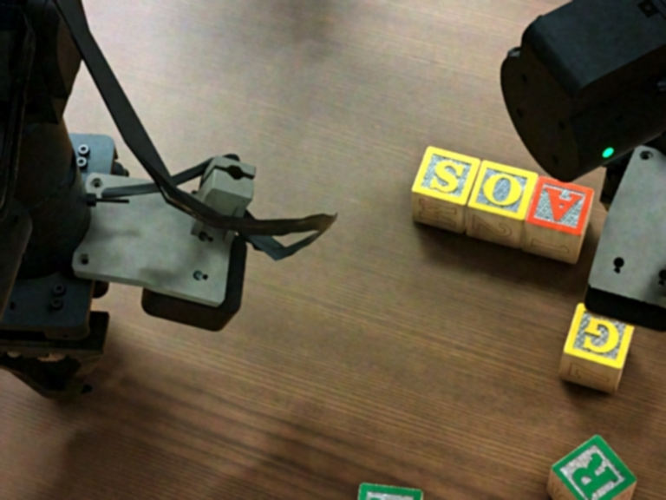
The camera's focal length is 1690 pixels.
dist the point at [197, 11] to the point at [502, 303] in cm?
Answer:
roughly 25.5 cm
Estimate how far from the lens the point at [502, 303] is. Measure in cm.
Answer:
roughly 87.9 cm
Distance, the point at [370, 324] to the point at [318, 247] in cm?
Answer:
roughly 5.3 cm
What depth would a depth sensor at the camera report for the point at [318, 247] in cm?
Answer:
roughly 89.9 cm
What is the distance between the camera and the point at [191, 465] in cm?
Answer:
roughly 84.0 cm
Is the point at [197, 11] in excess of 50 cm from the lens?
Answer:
yep
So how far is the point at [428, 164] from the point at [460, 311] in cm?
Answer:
roughly 7.9 cm
